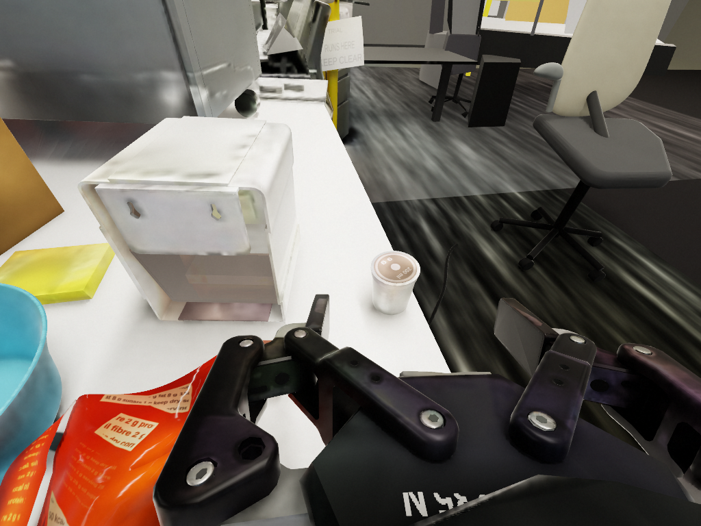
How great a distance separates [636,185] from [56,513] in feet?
4.887

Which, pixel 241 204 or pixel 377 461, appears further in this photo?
pixel 241 204

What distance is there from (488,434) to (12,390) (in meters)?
0.326

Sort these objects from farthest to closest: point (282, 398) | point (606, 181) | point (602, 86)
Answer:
point (602, 86), point (606, 181), point (282, 398)

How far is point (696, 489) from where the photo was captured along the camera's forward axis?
6.8 cm

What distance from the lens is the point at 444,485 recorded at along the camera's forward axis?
61 millimetres

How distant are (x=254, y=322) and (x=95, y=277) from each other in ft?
0.565

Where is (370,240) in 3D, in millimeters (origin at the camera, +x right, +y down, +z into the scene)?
(25, -29, 378)

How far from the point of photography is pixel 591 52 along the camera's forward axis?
50.23 inches

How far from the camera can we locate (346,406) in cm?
9.6

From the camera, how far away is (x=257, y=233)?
0.309m

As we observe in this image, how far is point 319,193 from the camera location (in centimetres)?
45.8

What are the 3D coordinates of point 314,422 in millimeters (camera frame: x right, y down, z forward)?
(-12, 55, 103)

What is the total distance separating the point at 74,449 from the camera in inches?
5.36

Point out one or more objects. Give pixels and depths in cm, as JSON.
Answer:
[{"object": "white box", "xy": [163, 211], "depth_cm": 19.2}, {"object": "chair", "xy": [613, 65], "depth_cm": 133.1}, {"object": "small lidded cup", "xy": [389, 270], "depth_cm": 27.0}]

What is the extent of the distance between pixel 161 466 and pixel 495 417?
13.9 cm

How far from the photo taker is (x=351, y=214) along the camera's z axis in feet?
1.373
